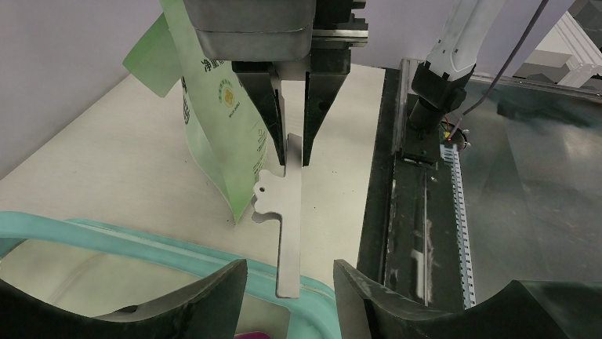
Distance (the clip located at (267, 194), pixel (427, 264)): 32 cm
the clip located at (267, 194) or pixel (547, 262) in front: the clip located at (267, 194)
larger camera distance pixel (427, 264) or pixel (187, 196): pixel (187, 196)
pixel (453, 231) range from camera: 41 cm
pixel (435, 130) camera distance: 51 cm
